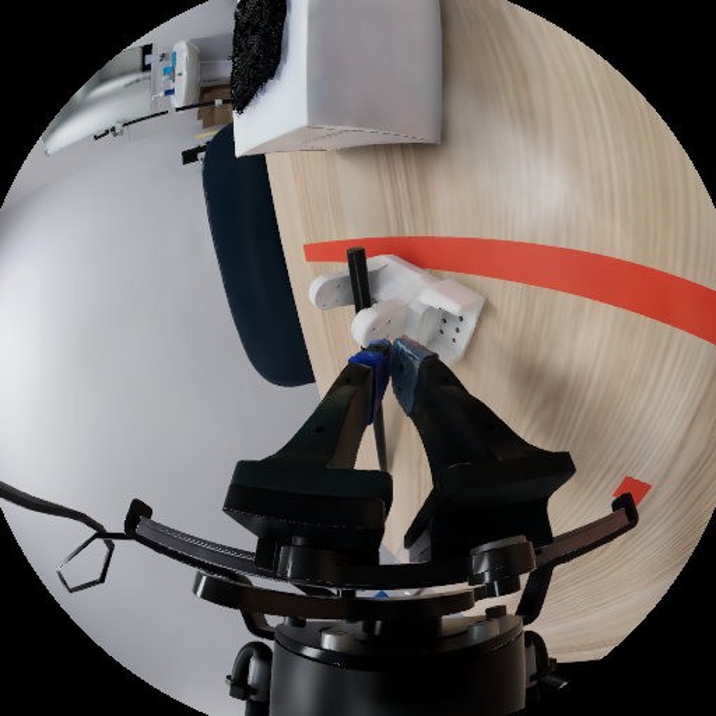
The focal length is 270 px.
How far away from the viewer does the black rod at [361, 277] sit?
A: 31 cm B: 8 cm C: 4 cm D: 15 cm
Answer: D
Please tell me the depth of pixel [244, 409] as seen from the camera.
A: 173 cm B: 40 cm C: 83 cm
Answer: C
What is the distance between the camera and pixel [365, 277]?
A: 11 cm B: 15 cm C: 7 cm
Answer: B
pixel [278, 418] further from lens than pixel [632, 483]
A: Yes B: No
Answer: A
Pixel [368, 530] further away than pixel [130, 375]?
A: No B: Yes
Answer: A
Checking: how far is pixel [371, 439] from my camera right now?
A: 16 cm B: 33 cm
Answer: B
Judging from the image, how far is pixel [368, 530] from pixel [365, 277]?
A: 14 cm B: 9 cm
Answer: A
